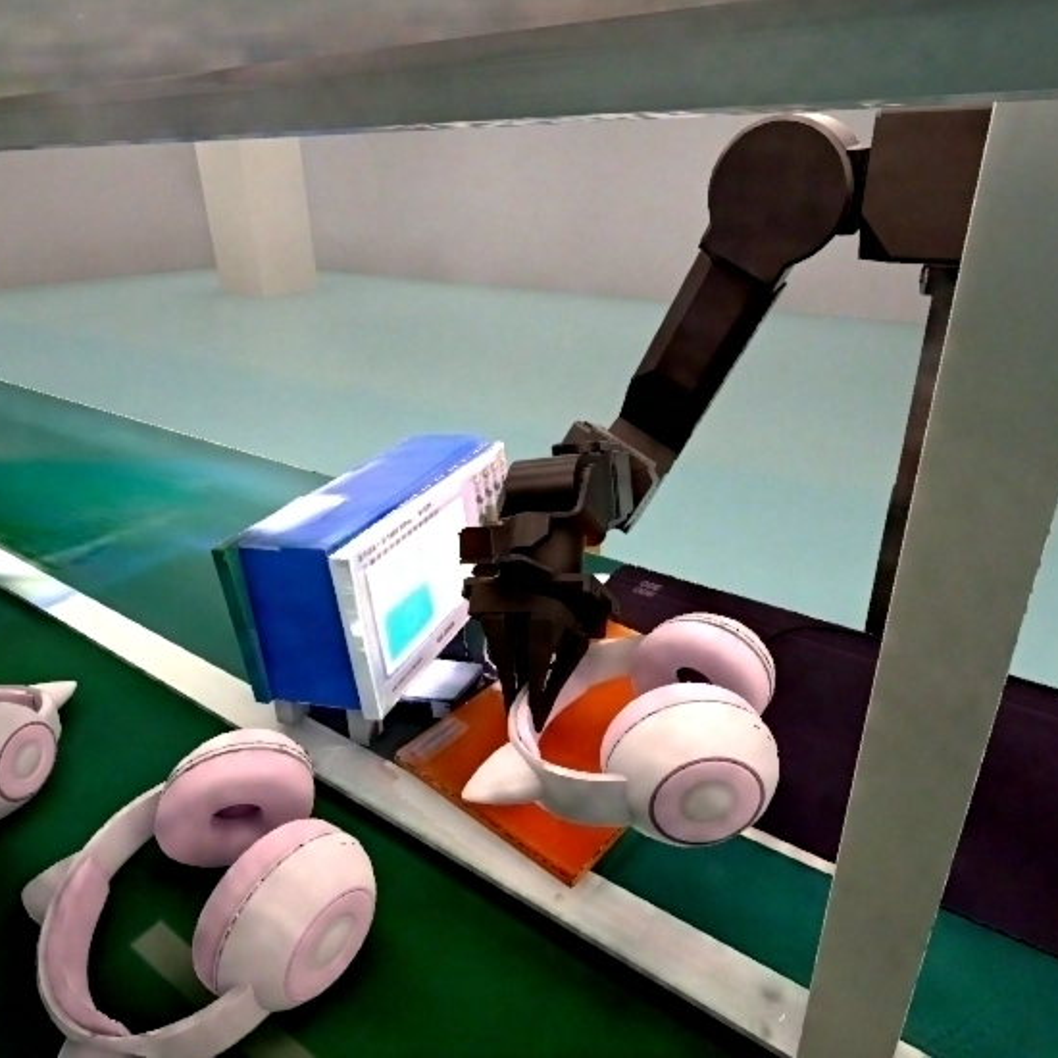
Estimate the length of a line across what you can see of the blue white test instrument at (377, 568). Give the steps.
Actual size ≈ 19.0 cm
Edge pixels: (331, 482), (428, 663)
Size in pixels = √((428 − 331)² + (663 − 482)²) = 205 px
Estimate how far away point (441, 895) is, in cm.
48.3
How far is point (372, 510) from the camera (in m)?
0.602
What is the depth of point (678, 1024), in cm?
40.9
